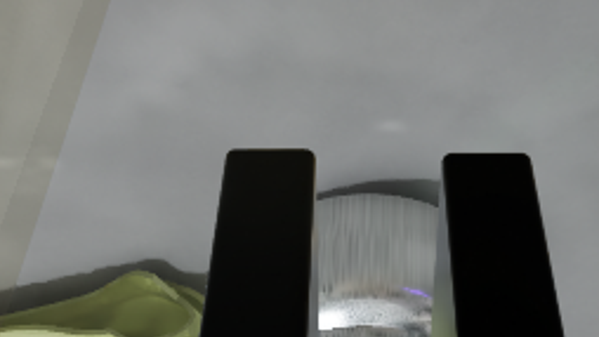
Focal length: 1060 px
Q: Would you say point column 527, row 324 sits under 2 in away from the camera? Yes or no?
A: No
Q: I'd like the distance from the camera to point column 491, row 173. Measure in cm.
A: Depth: 7.9 cm.
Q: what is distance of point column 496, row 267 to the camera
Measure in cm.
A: I'd estimate 7.2 cm.
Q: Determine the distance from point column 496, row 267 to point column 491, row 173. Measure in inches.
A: Estimated: 0.4 in.
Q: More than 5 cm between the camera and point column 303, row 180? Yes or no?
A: Yes
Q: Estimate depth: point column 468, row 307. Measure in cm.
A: Point column 468, row 307 sits about 6.9 cm away.
